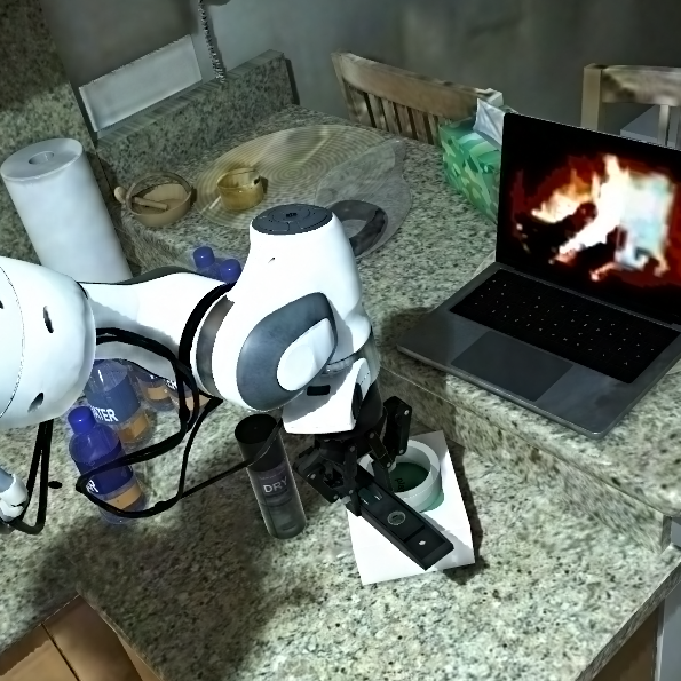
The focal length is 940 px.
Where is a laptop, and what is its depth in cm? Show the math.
Position in the image: (608, 248)
Edges: (517, 405), (639, 139)
Apparent size = √((639 − 517)² + (405 − 139)²) = 293 px
Physical size ≈ 34.3 cm
Depth = focal length × physical size ÷ apparent size = 940 × 34.3 ÷ 293 = 110.0 cm
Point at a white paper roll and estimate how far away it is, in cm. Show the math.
Position in the image: (45, 191)
Edges: (27, 232), (104, 202)
Apparent size = √((104 − 27)² + (232 − 202)²) = 83 px
Physical size ≈ 13.5 cm
Depth = focal length × physical size ÷ apparent size = 940 × 13.5 ÷ 83 = 152.9 cm
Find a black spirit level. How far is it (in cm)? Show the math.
Position in the image: (408, 531)
Edges: (381, 534), (407, 504)
Apparent size = √((407 − 381)² + (534 − 504)²) = 40 px
Physical size ≈ 4.2 cm
Depth = focal length × physical size ÷ apparent size = 940 × 4.2 ÷ 40 = 98.7 cm
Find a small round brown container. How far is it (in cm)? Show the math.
Position in the image: (174, 200)
Edges: (124, 198), (189, 198)
Apparent size = 189 − 124 = 65 px
Physical size ≈ 11.2 cm
Depth = focal length × physical size ÷ apparent size = 940 × 11.2 ÷ 65 = 162.0 cm
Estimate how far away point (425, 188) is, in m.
1.552
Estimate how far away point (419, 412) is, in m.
1.288
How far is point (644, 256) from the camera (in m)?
1.153
